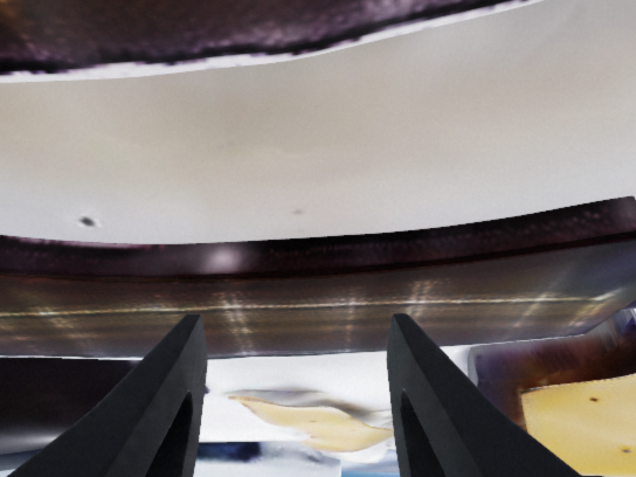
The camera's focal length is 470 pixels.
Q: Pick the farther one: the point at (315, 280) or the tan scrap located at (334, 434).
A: the tan scrap located at (334, 434)
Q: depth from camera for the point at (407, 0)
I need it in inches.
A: about 5.2 inches
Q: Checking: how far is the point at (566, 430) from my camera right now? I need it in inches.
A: about 13.9 inches
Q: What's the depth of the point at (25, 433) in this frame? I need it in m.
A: about 0.401 meters
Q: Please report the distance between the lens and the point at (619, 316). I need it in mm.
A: about 334 millimeters
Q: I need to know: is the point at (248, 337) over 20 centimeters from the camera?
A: yes
